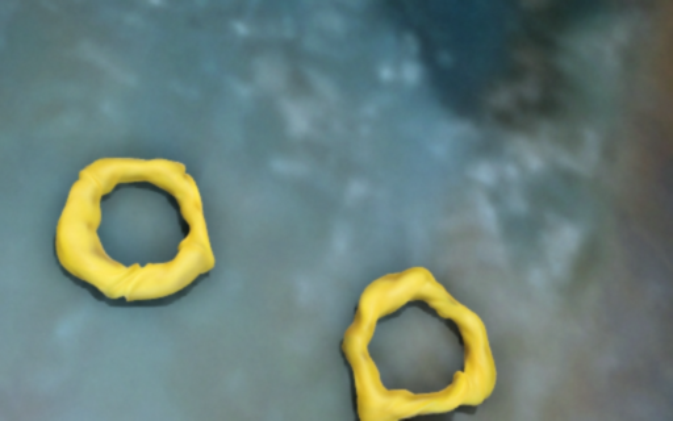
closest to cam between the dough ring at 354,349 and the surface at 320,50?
The dough ring at 354,349 is the nearer one.
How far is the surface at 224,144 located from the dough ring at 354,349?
Around 95mm, point to point.
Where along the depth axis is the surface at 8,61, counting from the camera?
Estimated at 470mm.
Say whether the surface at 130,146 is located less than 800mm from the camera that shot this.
Yes.
